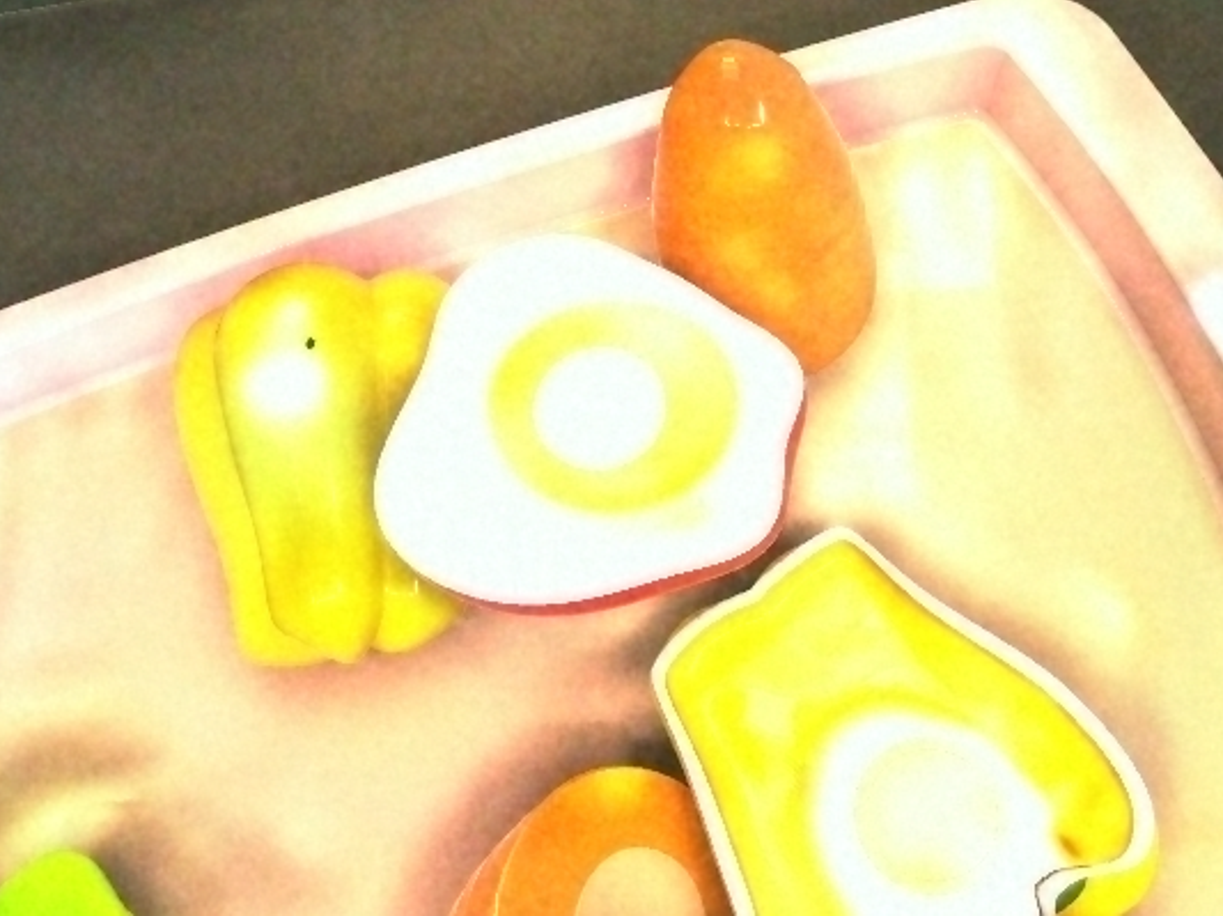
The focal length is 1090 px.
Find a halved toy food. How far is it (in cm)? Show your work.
Position in the image: (586, 386)
Endpoints: (420, 376), (784, 521)
Apparent span = √((784 − 420)² + (521 − 376)²) = 392 px
Actual span ≈ 5.1 cm
Depth = focal length × actual span ÷ apparent span = 1090 × 5.1 ÷ 392 = 14.2 cm
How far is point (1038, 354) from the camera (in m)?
0.16
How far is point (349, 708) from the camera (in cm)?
15.7
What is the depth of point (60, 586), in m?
0.17
